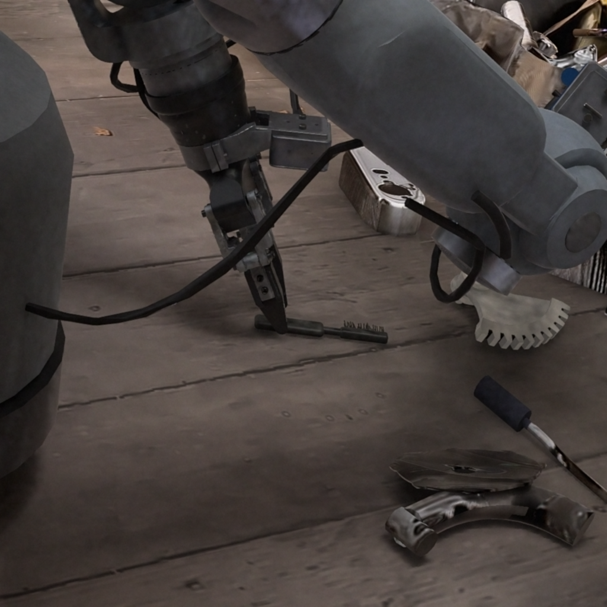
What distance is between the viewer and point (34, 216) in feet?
2.906

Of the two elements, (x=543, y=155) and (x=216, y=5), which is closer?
(x=216, y=5)

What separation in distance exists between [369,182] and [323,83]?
0.666 metres

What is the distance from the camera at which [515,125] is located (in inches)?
34.52

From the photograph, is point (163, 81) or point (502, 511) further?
point (163, 81)

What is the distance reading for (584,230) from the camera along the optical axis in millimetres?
957

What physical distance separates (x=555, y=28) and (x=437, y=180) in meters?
0.963

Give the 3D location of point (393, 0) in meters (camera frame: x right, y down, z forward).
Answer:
(0.042, -0.142, 0.798)

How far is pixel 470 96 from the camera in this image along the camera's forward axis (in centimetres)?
84.5

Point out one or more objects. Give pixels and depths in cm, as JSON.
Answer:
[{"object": "small dark grey brush", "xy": [362, 336], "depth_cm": 125.5}, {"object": "curved grey metal component", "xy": [534, 508], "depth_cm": 105.0}, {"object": "crumpled dark brown sheet", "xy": [438, 477], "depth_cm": 105.8}, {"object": "dark blue handled screwdriver", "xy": [514, 411], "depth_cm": 117.1}]

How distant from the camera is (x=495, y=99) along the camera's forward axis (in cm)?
85.7

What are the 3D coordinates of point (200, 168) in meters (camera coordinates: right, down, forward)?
(-0.072, -0.094, 1.179)

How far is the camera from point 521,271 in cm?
98.1

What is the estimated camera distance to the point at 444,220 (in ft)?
3.057

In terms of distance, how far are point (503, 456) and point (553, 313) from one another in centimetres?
23.2

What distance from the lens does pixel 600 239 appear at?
0.975 meters

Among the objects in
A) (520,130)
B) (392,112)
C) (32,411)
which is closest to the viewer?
(392,112)

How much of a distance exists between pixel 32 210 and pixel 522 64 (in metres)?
0.709
